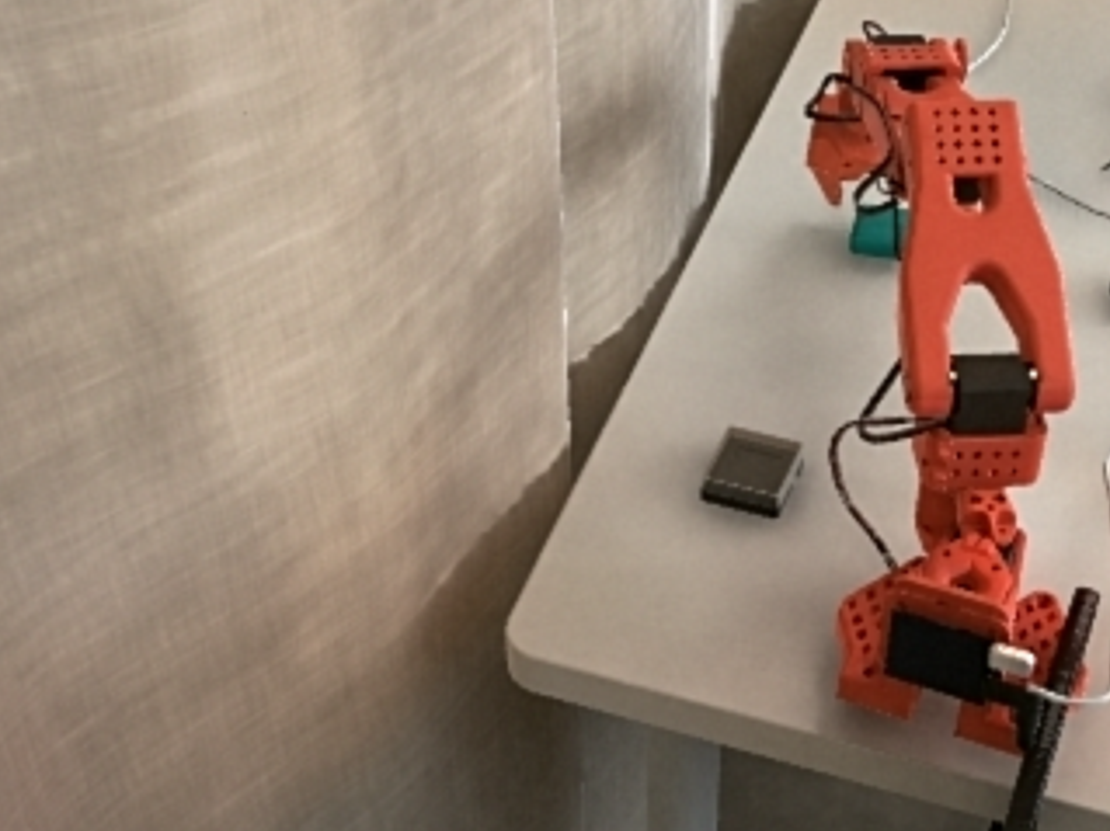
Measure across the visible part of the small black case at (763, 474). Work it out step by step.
Actual span: about 4.5 cm
Edge pixels: (710, 461), (796, 483)
Span in the image = sqrt((796 - 710)^2 + (483 - 461)^2) = 89 px
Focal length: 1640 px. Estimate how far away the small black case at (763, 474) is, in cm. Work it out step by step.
Depth = focal length * actual span / span in the image = 1640 * 4.5 / 89 = 82.9 cm
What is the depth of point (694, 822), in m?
0.895
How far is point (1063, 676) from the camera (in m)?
0.669
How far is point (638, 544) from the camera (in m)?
0.810
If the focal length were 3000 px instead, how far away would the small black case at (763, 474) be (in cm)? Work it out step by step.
Depth = focal length * actual span / span in the image = 3000 * 4.5 / 89 = 151.7 cm
